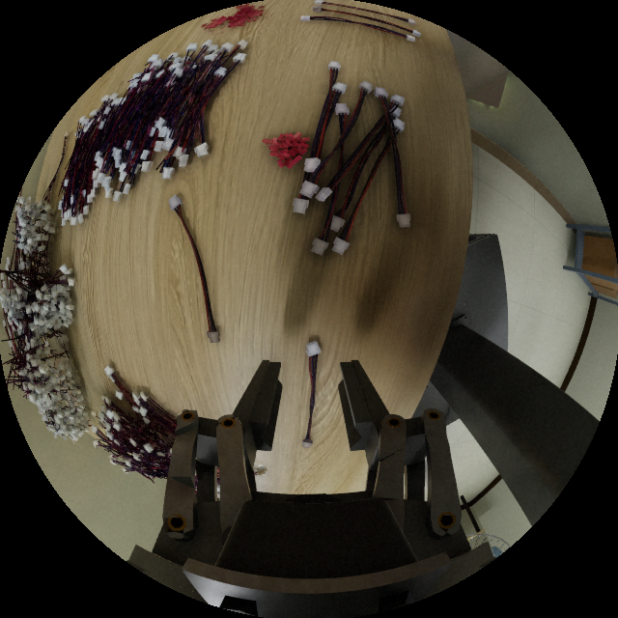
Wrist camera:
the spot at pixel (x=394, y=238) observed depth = 142 millimeters.
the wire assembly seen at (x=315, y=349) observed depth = 159 millimeters.
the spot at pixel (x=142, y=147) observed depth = 106 millimeters.
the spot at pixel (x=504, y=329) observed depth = 499 millimeters.
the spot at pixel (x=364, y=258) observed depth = 146 millimeters.
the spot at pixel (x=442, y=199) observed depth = 132 millimeters.
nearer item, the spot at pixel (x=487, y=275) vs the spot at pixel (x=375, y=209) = The spot at pixel (x=375, y=209).
